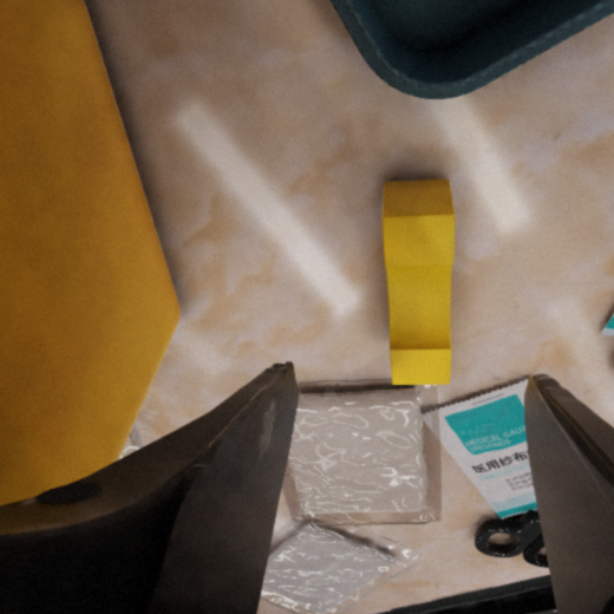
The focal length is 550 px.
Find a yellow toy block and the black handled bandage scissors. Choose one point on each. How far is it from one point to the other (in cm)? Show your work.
Yellow toy block: at (406, 243), depth ~ 18.0 cm
Black handled bandage scissors: at (517, 528), depth ~ 31.0 cm
Gap in the image plane ~ 16.6 cm
Depth gap = 31.0 - 18.0 = 13.0 cm
Straight-line distance = sqrt(gap in the image plane**2 + depth gap**2) = sqrt(16.6**2 + 13.0**2) = 21.1 cm
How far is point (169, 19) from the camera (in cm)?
16.8
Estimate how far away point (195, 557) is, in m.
0.087
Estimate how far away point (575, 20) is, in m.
0.133
